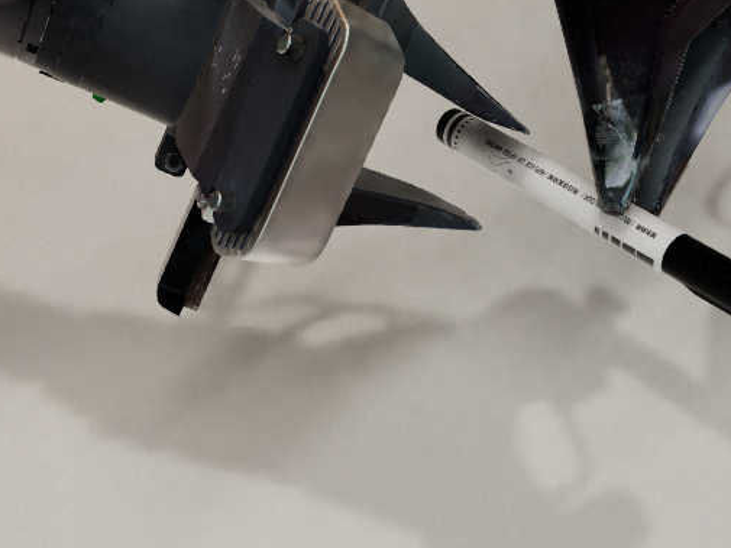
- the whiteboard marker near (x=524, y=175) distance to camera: 45.2 cm
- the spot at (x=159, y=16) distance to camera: 39.3 cm
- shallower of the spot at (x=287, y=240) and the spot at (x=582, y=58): the spot at (x=287, y=240)
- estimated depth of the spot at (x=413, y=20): 41.3 cm
